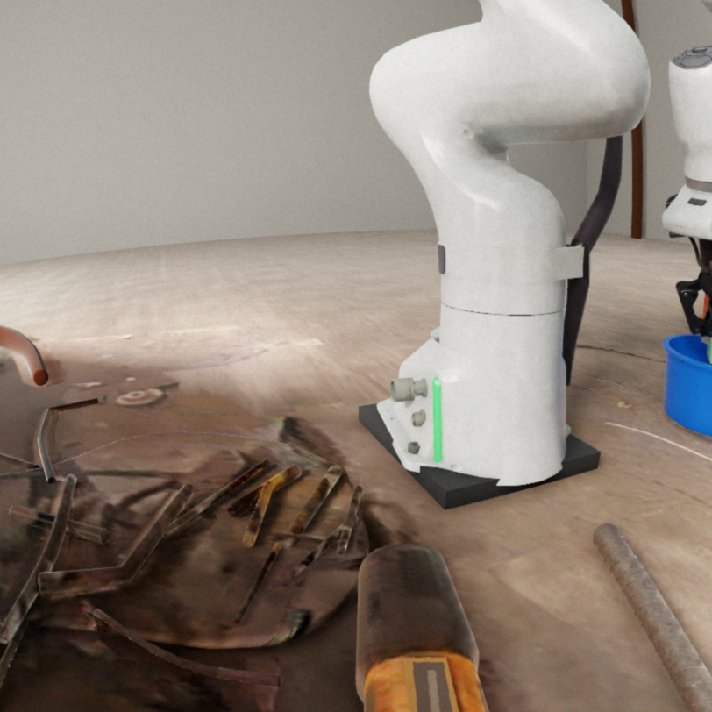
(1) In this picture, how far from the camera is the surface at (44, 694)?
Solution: The depth is 23 centimetres.
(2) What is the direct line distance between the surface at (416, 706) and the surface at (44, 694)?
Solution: About 21 centimetres.
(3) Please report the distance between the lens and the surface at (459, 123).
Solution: Roughly 41 centimetres from the viewpoint.
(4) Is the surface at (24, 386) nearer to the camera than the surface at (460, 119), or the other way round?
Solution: It looks like the surface at (460, 119) is nearer.
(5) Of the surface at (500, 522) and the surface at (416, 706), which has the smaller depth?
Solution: The surface at (416, 706) is the nearer one.
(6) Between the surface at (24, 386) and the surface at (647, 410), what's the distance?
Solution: About 88 centimetres, straight-line.
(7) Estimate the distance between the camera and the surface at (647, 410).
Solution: I'd estimate 62 centimetres.
